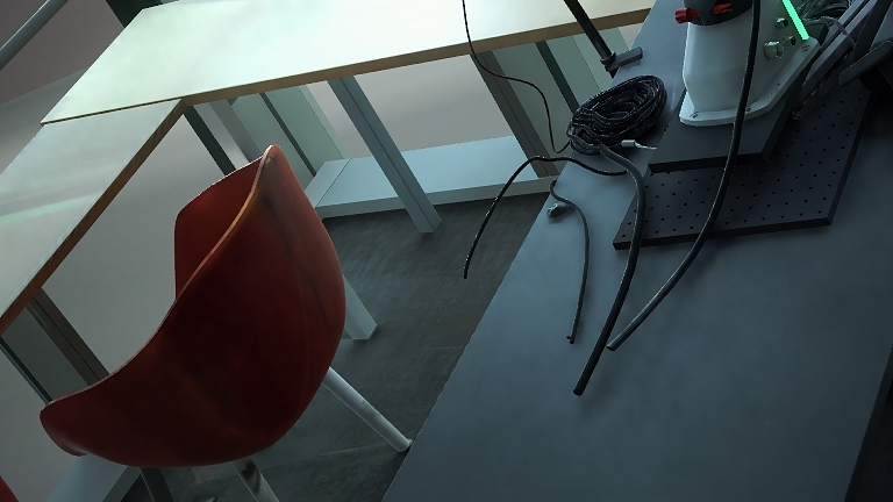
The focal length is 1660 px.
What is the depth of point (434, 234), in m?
4.11
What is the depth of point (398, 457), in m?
3.48
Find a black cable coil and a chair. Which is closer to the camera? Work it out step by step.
Black cable coil: at (619, 97), depth ≈ 250.8 cm
Chair: at (222, 322), depth ≈ 283.2 cm
Comparison: 250.8 < 283.2
Closer to the camera: black cable coil
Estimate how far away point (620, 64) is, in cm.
260.5
